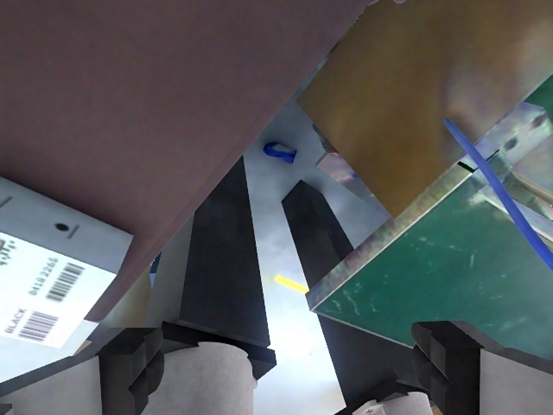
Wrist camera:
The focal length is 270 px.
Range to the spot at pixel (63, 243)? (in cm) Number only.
14.0
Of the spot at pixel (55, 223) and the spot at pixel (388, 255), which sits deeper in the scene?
spot at pixel (388, 255)
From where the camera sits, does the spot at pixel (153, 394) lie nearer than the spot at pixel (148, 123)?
no
